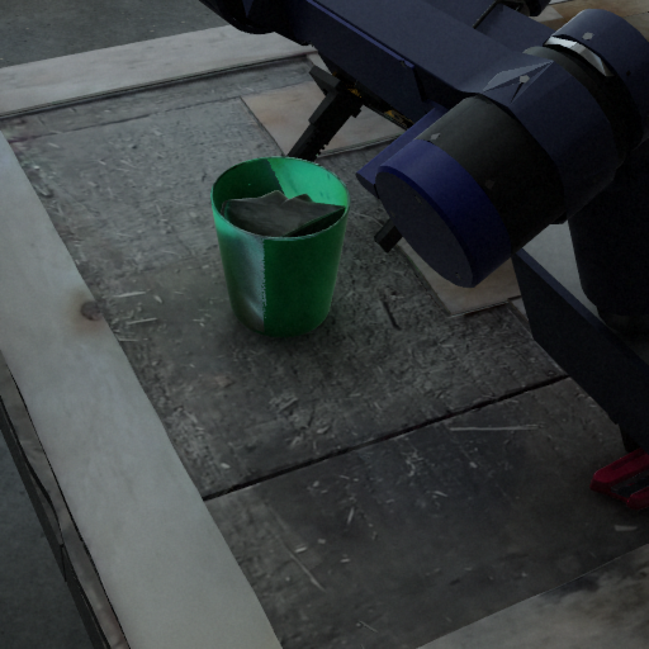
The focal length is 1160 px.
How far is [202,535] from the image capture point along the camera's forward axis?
0.595 meters

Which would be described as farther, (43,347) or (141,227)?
(141,227)

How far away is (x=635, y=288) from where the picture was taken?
48.0 centimetres

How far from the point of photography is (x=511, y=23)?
0.694 meters

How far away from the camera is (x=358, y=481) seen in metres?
0.635

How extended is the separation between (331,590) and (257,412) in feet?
0.415

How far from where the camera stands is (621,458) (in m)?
0.645

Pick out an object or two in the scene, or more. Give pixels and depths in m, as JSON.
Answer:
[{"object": "green cup", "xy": [298, 294], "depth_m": 0.685}]

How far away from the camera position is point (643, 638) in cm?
56.7

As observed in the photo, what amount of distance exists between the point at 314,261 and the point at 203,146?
0.234 metres

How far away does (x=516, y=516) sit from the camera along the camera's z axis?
62.4 cm

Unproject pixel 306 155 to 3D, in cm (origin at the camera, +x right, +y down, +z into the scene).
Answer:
(-1.2, -10.8, 74.2)

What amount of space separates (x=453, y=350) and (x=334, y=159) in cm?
21.5

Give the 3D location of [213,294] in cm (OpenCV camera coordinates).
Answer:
(-7.1, -1.9, 74.2)

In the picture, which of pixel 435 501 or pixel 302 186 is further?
pixel 302 186

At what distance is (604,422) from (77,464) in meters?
0.302

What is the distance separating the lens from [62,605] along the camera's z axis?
4.657ft

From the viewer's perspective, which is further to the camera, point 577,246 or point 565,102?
point 577,246
